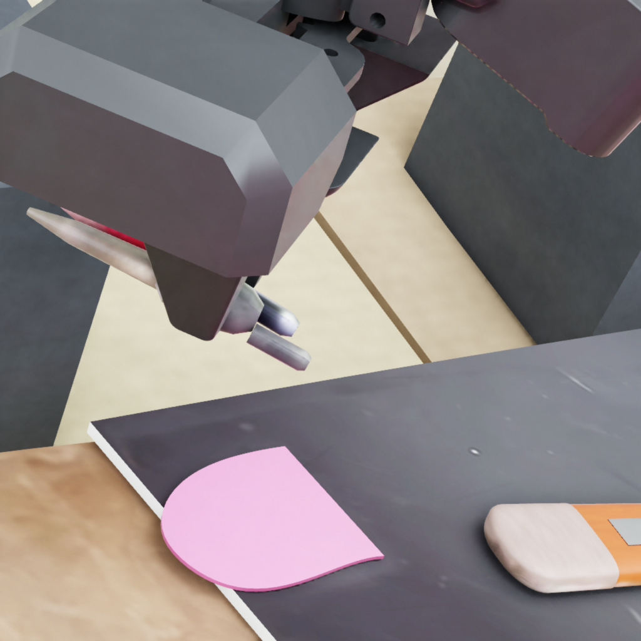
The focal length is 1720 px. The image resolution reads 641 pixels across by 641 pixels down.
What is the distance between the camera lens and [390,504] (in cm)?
42.0

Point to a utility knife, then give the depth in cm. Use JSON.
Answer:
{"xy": [538, 543], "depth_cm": 40.9}

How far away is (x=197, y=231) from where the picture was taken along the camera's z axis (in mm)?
290

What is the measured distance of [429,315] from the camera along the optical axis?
2.400 ft

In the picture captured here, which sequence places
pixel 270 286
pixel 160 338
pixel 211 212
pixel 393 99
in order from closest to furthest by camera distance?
pixel 211 212 < pixel 160 338 < pixel 270 286 < pixel 393 99

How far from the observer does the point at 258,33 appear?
1.011 feet

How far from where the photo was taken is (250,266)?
29.3cm

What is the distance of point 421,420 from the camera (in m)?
0.457

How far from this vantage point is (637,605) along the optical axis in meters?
0.416

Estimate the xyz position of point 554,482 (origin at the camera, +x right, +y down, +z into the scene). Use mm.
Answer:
(62, 43, 451)

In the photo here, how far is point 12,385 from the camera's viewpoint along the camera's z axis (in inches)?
21.69

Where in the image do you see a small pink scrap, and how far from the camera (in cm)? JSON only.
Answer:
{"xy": [278, 521], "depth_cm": 39.8}

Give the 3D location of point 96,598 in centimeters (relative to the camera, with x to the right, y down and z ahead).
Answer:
(-4.8, 5.9, 36.5)

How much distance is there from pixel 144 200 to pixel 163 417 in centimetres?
13.9

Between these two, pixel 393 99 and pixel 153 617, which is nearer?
pixel 153 617

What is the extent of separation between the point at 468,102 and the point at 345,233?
80mm

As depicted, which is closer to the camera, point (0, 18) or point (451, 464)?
point (451, 464)

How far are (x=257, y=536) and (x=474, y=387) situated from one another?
110mm

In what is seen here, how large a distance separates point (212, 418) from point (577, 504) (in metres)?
0.094
